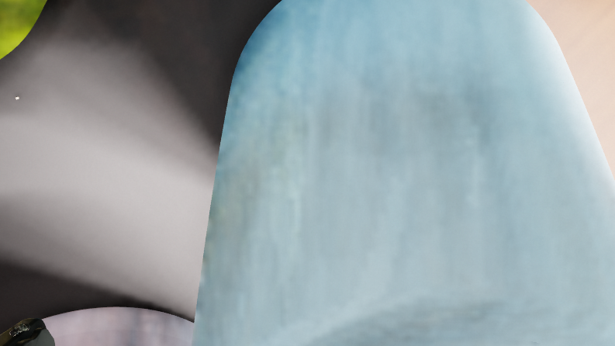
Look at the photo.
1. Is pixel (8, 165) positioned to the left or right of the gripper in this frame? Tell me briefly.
To reach pixel (8, 165), the hand has to go left.
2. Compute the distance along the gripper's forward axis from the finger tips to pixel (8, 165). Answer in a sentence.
Projected onto the approach axis, the distance from the fingertips to pixel (8, 165) comes to 45 millimeters.
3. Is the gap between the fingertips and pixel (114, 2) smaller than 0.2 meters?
Yes.
